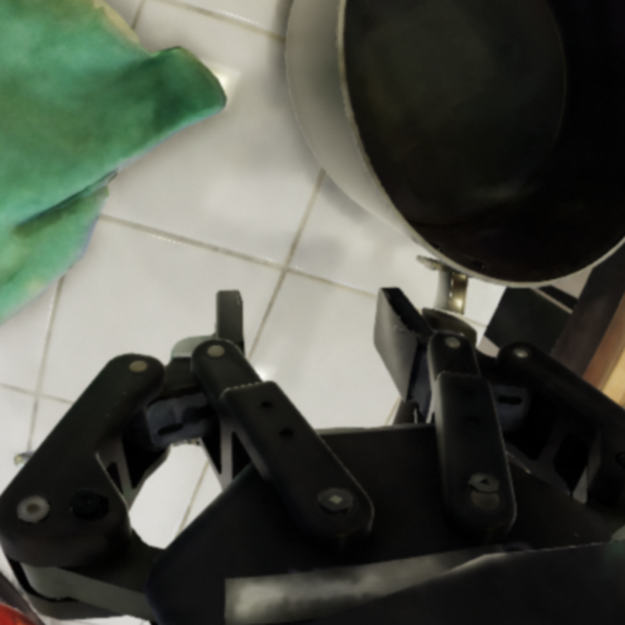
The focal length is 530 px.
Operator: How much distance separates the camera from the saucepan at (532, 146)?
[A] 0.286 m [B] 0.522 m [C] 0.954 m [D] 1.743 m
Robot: [A] 0.286 m
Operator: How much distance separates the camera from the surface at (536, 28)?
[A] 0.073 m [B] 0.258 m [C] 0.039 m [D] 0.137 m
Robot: [B] 0.258 m
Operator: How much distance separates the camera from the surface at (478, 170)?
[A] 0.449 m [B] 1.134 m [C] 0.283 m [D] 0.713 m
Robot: [C] 0.283 m
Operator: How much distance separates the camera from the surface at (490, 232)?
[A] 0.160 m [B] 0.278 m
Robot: [B] 0.278 m
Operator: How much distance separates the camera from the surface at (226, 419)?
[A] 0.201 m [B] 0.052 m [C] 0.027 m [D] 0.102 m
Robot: [D] 0.102 m
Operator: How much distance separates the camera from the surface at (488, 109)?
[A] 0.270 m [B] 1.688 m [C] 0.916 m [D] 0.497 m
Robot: [A] 0.270 m
